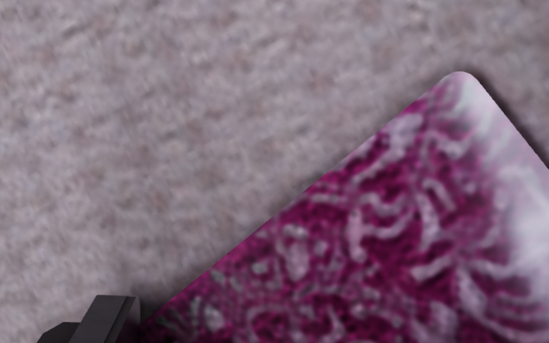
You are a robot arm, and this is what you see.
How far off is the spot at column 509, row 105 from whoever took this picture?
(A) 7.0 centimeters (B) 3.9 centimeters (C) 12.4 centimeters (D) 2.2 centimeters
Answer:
(C)
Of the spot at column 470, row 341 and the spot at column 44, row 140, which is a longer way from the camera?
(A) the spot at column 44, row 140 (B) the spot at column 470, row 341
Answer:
(A)
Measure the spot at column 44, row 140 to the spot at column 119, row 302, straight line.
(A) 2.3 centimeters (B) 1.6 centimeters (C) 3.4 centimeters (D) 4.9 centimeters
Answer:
(C)
